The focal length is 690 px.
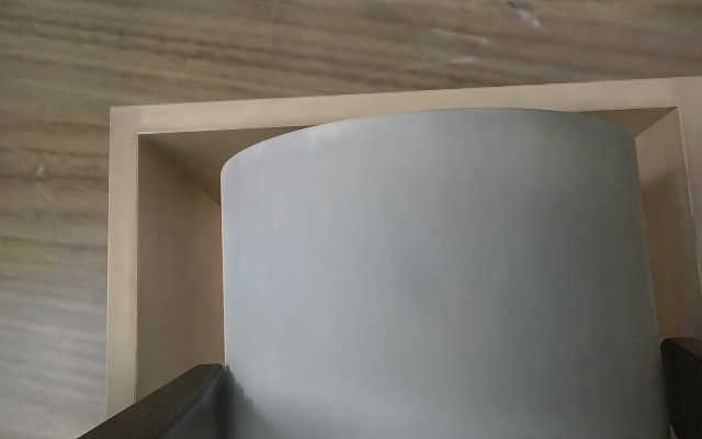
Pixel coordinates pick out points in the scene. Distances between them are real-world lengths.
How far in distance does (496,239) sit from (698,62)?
17.4cm

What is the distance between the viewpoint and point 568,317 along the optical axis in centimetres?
8.7

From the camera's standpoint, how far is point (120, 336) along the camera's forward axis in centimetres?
12.4

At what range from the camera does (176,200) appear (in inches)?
6.13

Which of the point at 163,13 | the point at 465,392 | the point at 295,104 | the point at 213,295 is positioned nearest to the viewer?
the point at 465,392

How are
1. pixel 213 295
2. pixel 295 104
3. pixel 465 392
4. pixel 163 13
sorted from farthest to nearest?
pixel 163 13
pixel 213 295
pixel 295 104
pixel 465 392

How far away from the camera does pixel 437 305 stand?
0.278 feet

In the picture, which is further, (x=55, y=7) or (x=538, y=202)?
(x=55, y=7)

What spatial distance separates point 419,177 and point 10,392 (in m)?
0.18

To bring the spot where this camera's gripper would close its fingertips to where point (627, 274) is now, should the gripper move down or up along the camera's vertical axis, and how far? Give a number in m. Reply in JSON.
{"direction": "up", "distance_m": 0.018}

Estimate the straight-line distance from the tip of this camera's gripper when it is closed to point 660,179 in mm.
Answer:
66

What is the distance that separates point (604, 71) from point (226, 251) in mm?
162

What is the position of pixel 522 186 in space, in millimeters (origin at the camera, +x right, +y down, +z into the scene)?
(22, -4, 88)

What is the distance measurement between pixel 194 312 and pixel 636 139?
10.8 cm

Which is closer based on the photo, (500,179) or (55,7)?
(500,179)

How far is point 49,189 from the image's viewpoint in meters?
0.22

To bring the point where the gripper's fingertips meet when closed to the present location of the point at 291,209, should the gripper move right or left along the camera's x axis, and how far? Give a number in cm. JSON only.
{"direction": "left", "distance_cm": 2.0}

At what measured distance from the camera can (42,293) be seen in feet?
0.71

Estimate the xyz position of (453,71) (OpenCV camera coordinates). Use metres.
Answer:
(0.033, -0.048, 0.224)

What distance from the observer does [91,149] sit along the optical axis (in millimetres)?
223

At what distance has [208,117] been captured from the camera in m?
0.13

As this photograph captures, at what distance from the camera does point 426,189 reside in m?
0.09

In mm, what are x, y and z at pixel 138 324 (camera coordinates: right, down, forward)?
(-39, 19, 126)

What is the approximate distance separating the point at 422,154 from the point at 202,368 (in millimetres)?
47

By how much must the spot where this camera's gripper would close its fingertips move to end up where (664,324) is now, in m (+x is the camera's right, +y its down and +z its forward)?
(0.051, -0.005, 0.030)

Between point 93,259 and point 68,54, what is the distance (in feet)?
0.23
